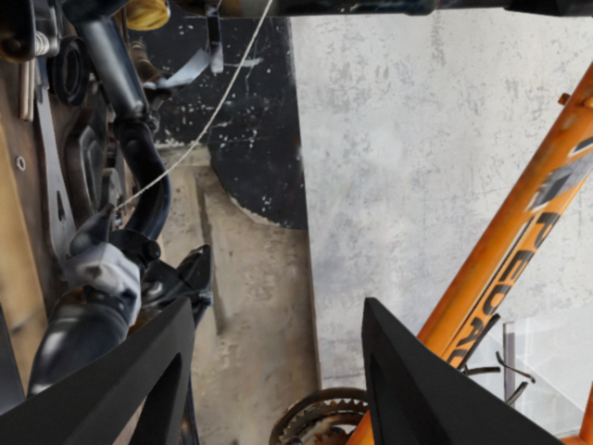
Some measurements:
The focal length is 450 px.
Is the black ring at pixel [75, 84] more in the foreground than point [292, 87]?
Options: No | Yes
Yes
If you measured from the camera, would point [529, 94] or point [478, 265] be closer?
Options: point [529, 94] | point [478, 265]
point [478, 265]
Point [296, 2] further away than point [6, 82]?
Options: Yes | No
Yes
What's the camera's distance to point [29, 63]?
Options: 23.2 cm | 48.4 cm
23.2 cm
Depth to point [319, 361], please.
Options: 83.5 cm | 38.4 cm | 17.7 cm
83.5 cm
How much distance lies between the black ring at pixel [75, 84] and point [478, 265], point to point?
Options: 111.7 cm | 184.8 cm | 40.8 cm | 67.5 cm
40.8 cm
